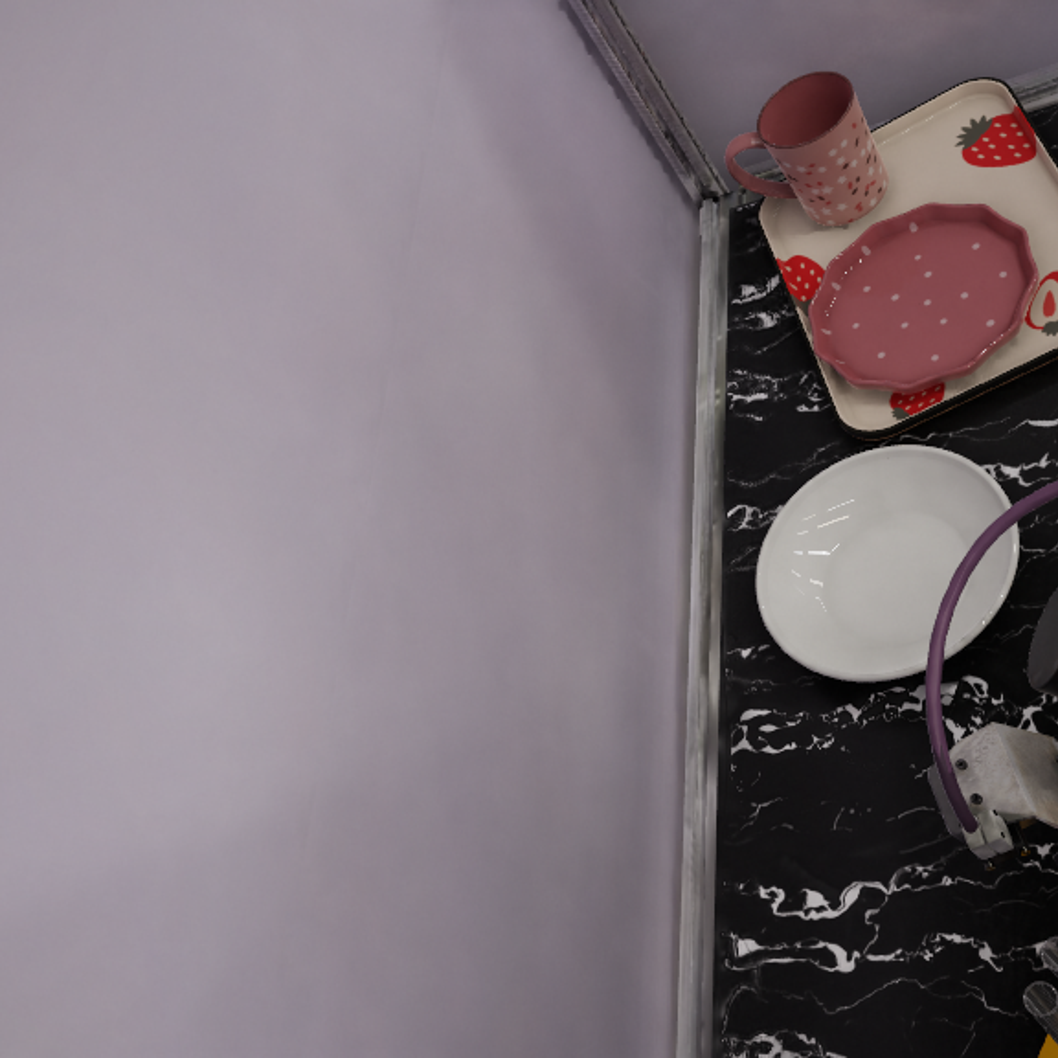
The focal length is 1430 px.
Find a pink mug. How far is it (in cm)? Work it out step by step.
Position in the image: (798, 135)
Edge pixels: (765, 102), (872, 210)
Apparent size = sqrt((872 - 765)^2 + (210 - 102)^2) = 152 px
True size ≈ 14.2 cm
Distance from the camera = focal length * true size / apparent size = 1430 * 14.2 / 152 = 133.6 cm
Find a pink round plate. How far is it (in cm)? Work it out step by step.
Position in the image: (895, 280)
Edge pixels: (811, 334), (1034, 260)
Apparent size = sqrt((1034 - 811)^2 + (334 - 260)^2) = 235 px
True size ≈ 19.6 cm
Distance from the camera = focal length * true size / apparent size = 1430 * 19.6 / 235 = 119.3 cm
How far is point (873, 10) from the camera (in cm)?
136.3
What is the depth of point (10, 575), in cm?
61.7
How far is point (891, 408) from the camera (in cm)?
122.6
